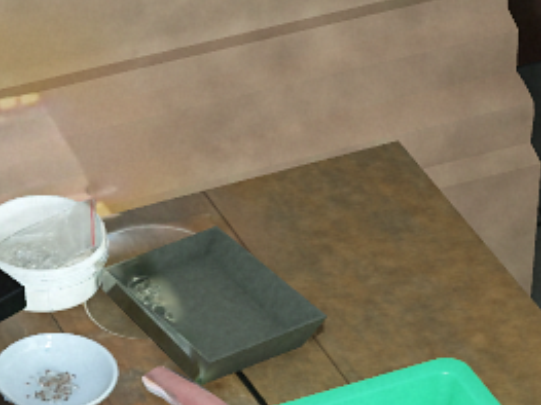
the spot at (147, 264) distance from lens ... 3.2 meters
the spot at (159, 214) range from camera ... 3.3 meters
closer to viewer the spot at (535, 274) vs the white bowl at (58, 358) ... The white bowl at (58, 358)
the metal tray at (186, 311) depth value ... 3.2 meters
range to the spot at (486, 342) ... 3.2 meters
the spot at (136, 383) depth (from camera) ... 3.1 meters
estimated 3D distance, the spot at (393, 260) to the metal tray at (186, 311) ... 0.2 meters
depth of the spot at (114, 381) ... 3.1 meters
